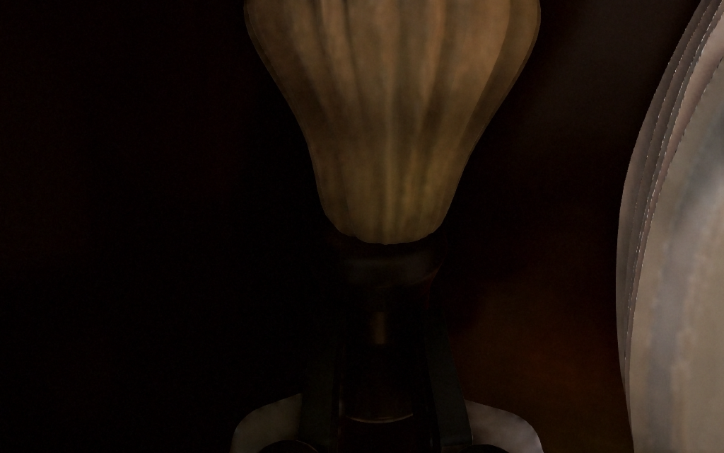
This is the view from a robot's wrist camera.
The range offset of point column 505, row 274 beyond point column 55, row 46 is 0.068 m.
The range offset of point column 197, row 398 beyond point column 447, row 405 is 0.022 m.
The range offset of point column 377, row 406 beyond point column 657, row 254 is 0.050 m.
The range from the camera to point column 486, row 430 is 0.100 m.
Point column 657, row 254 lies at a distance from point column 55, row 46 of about 0.089 m.
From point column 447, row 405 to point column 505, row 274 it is 0.054 m.
